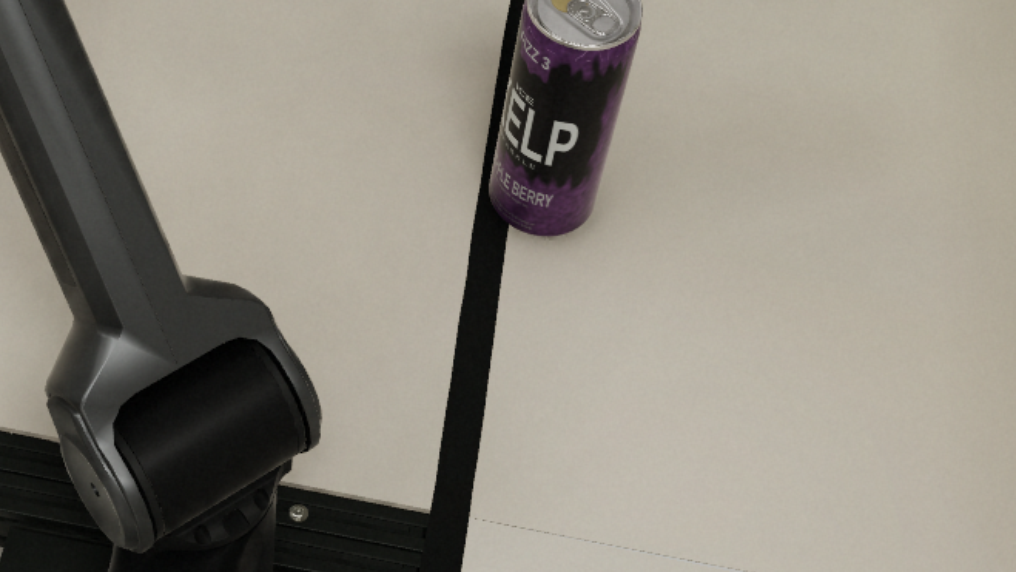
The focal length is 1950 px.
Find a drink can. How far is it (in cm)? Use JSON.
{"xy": [558, 114], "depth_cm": 93.7}
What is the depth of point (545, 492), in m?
0.924
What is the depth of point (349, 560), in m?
0.907
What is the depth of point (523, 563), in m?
0.901
